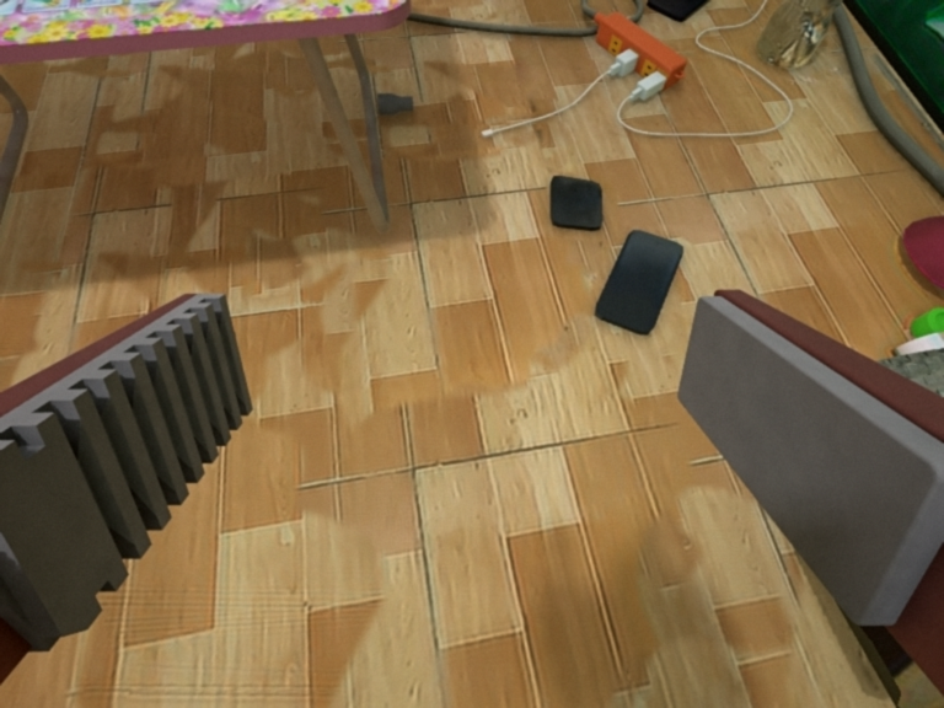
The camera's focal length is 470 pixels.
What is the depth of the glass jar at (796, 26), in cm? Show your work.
True size ≈ 9.3 cm
Endpoints: (773, 13), (820, 40)
Apparent size = √((820 - 773)² + (40 - 13)²) = 54 px
Distance from the camera = focal length × true size / apparent size = 470 × 9.3 / 54 = 80.9 cm
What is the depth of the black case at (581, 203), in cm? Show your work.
True size ≈ 7.8 cm
Endpoints: (549, 203), (601, 203)
Apparent size = 601 - 549 = 52 px
Distance from the camera = focal length × true size / apparent size = 470 × 7.8 / 52 = 70.5 cm
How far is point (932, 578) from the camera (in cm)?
3.9
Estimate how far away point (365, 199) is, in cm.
59.7
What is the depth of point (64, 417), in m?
0.043
